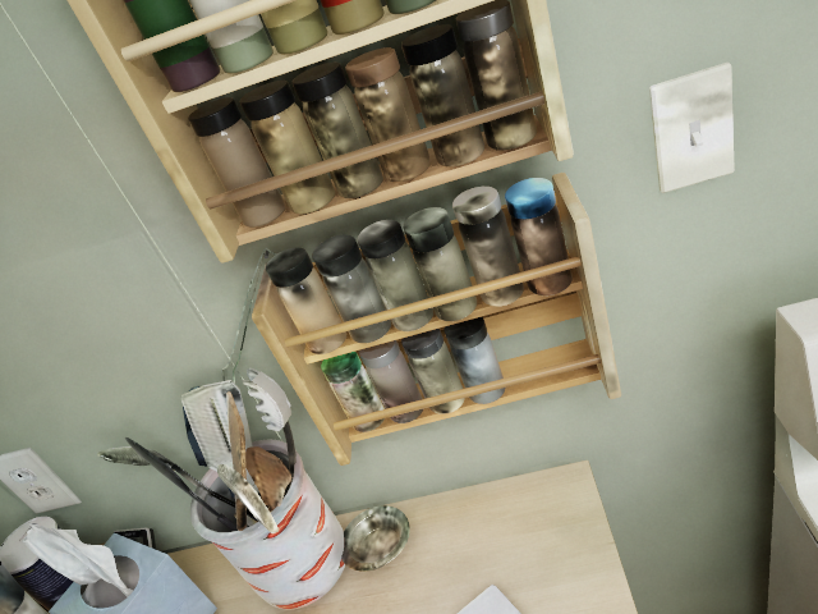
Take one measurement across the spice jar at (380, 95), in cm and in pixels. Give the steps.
Real span ≈ 4.4 cm
Endpoints: (357, 103), (407, 86)
Span in pixels = √((407 - 357)² + (103 - 86)²) = 53 px
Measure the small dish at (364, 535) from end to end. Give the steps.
Real span ≈ 9.8 cm
Endpoints: (346, 566), (401, 511)
Span in pixels = √((401 - 346)² + (566 - 511)²) = 78 px
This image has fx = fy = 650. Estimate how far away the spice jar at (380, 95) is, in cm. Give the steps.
Distance from the camera = focal length × real span / span in pixels = 650 × 4.4 / 53 = 54.0 cm
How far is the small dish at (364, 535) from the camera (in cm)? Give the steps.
Distance from the camera = focal length × real span / span in pixels = 650 × 9.8 / 78 = 81.7 cm
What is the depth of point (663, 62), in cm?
58.4
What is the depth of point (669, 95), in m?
0.59
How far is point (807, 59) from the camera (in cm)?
58.6
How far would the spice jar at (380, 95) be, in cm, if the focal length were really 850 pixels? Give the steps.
Distance from the camera = focal length × real span / span in pixels = 850 × 4.4 / 53 = 70.6 cm
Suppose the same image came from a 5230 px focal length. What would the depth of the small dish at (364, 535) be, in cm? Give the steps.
Distance from the camera = focal length × real span / span in pixels = 5230 × 9.8 / 78 = 657.1 cm
